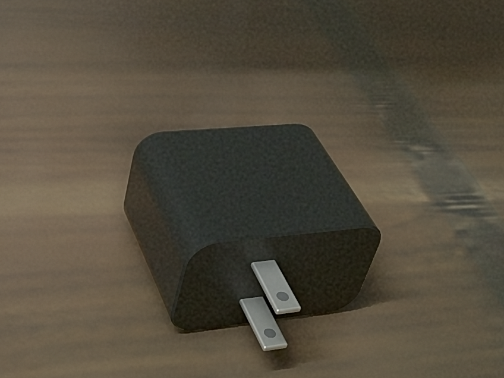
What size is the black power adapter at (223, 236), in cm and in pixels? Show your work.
Actual size: about 5.6 cm
Edge pixels: (155, 282), (334, 163)
Apparent size = sqrt((334 - 155)^2 + (282 - 163)^2) = 215 px
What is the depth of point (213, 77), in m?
0.352
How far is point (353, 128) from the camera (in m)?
0.345
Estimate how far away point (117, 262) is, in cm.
27.4
